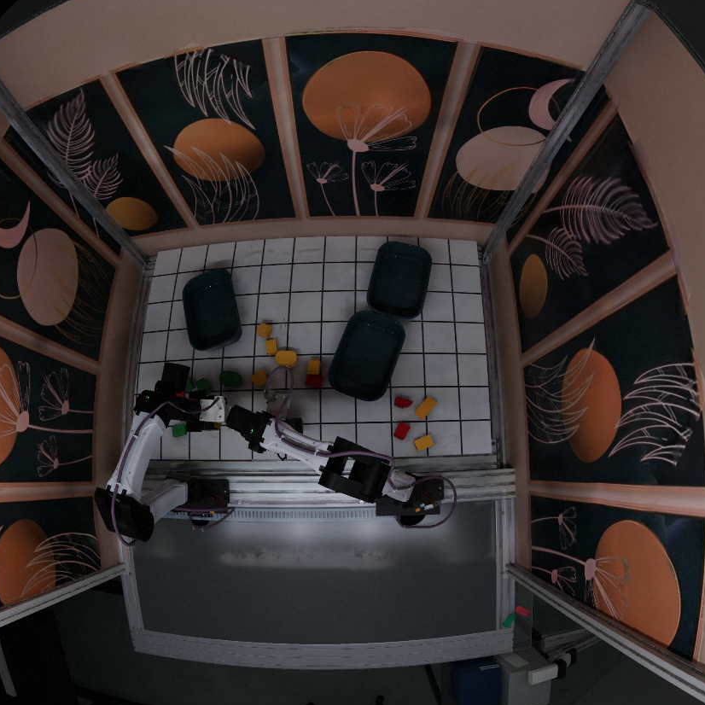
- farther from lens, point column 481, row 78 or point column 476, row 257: Point column 476, row 257
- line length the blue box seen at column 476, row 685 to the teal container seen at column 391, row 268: 1.298 m
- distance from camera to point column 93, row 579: 0.814 m
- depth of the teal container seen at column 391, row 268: 1.219 m
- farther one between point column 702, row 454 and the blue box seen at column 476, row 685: The blue box seen at column 476, row 685
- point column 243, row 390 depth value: 1.130 m
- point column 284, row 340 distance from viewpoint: 1.168 m
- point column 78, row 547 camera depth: 0.825 m
